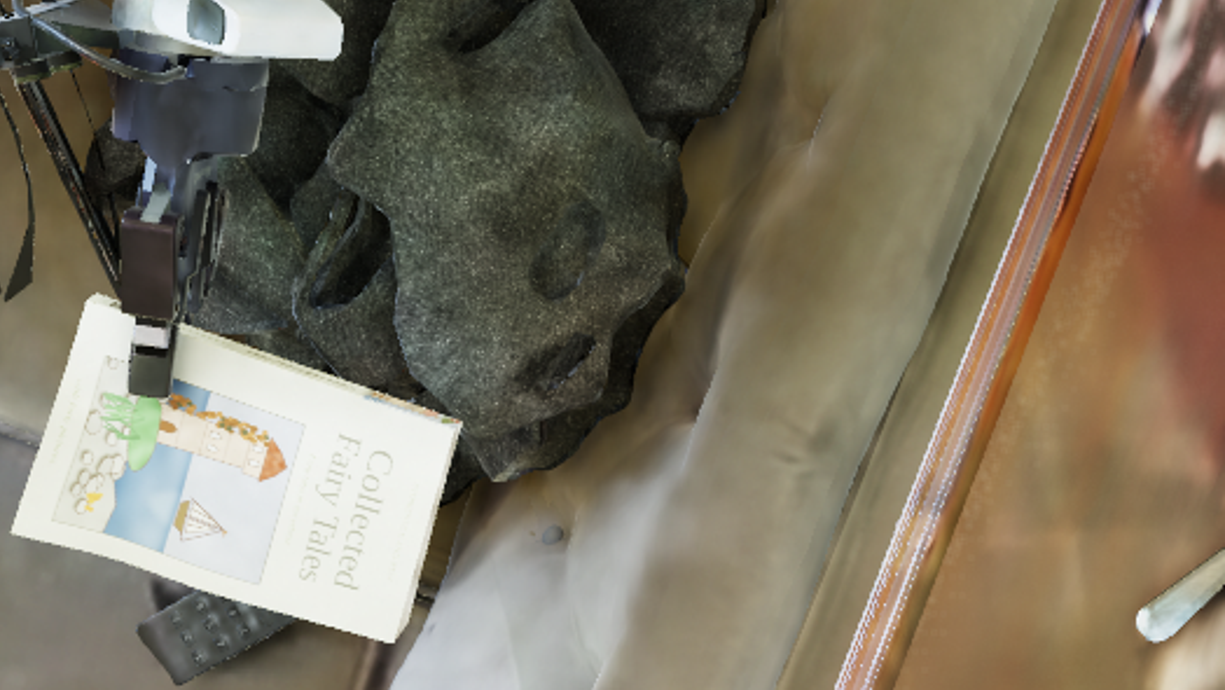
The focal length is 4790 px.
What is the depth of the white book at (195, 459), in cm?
241.9
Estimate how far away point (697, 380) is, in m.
2.576
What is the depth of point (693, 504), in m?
2.478
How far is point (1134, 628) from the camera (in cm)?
212.2
